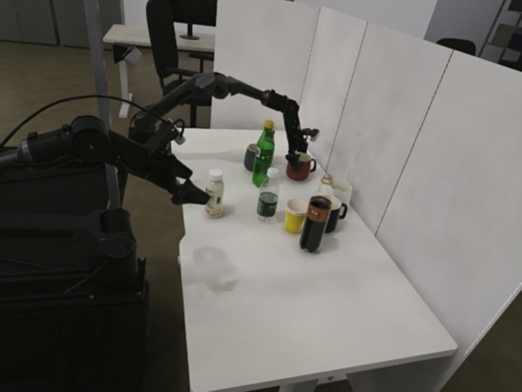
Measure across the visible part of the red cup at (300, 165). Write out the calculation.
Physical size ≈ 11.7 cm
Opposite edges: (291, 179), (309, 155)
Size in pixels = sqrt((309 - 291)^2 + (179 - 155)^2) = 30 px
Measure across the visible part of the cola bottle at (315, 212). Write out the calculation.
Physical size ≈ 6.1 cm
Opposite edges: (306, 210), (329, 215)
Size in pixels = sqrt((329 - 306)^2 + (215 - 210)^2) = 24 px
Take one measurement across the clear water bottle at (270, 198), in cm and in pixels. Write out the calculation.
Physical size ≈ 5.8 cm
Opposite edges: (258, 197), (277, 200)
Size in pixels = sqrt((277 - 258)^2 + (200 - 197)^2) = 19 px
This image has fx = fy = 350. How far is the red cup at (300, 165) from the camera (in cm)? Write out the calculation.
Depth = focal length * physical size / size in pixels = 350 * 11.7 / 30 = 136.5 cm
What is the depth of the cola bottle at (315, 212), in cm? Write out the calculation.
Depth = focal length * physical size / size in pixels = 350 * 6.1 / 24 = 89.0 cm
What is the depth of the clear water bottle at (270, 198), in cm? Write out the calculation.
Depth = focal length * physical size / size in pixels = 350 * 5.8 / 19 = 106.8 cm
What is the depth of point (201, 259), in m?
0.91
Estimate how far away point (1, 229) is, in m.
0.59
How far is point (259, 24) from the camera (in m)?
1.45
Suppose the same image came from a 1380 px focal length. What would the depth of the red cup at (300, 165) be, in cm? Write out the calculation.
Depth = focal length * physical size / size in pixels = 1380 * 11.7 / 30 = 538.2 cm
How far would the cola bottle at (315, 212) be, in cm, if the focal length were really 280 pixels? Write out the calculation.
Depth = focal length * physical size / size in pixels = 280 * 6.1 / 24 = 71.2 cm
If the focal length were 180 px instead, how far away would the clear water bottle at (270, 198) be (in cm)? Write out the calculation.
Depth = focal length * physical size / size in pixels = 180 * 5.8 / 19 = 54.9 cm
